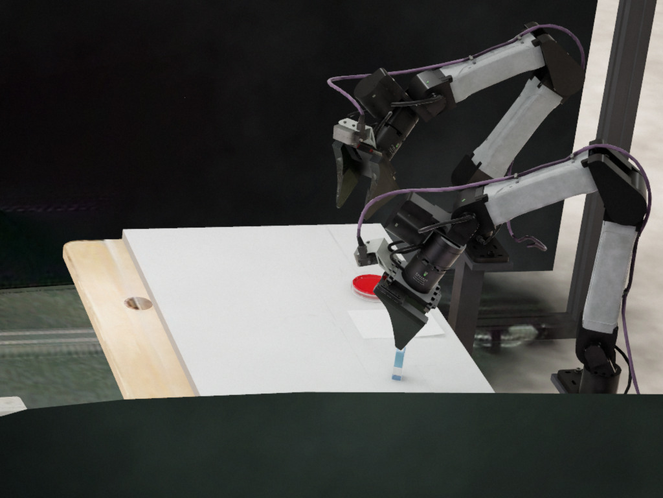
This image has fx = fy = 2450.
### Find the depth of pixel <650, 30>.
5.32 metres

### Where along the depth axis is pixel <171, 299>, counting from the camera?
4.25 metres

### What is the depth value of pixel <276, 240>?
4.51 metres

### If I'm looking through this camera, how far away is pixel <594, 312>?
3.94 metres

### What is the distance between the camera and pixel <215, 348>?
4.10 metres

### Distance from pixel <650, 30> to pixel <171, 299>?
1.55 metres

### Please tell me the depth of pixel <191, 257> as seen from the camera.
4.40 metres

